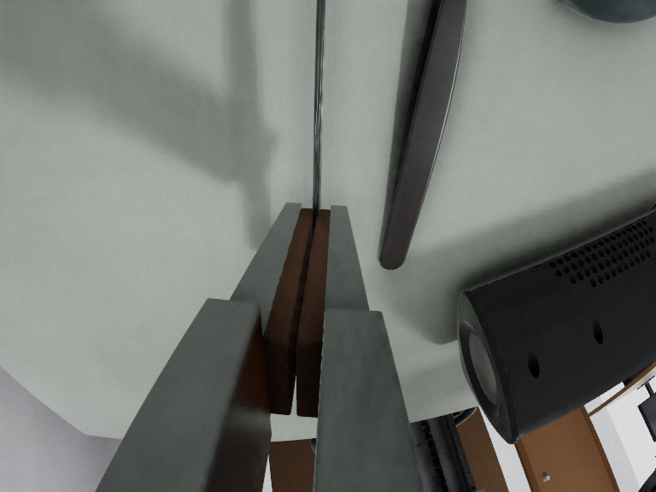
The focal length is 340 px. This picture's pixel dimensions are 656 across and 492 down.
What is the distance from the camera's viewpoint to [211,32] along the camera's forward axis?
65 mm

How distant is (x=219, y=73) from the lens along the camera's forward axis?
0.237 feet

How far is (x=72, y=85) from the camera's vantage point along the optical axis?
0.06 m

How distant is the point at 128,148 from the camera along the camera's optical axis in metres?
0.08

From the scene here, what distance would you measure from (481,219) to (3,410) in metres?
0.31

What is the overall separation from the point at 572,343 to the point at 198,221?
0.482 ft

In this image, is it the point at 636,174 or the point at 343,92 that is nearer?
the point at 343,92

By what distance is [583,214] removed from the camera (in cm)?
12.9

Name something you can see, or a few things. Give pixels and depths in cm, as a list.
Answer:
- dark tweezers [425, 142]: 8.8 cm
- black curved cover [573, 329]: 11.0 cm

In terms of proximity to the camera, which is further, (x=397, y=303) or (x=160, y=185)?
(x=397, y=303)

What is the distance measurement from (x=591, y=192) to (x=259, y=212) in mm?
142

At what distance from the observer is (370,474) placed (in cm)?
1.8

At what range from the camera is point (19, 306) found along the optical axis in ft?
0.37

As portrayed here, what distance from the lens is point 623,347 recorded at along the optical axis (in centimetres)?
10.2

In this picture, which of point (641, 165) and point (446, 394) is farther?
point (446, 394)

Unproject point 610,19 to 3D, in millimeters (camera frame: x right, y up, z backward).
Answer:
(85, 68, -60)

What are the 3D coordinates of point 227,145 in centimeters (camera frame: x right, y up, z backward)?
(-2.7, 2.7, -8.6)

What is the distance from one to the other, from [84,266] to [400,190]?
0.12m
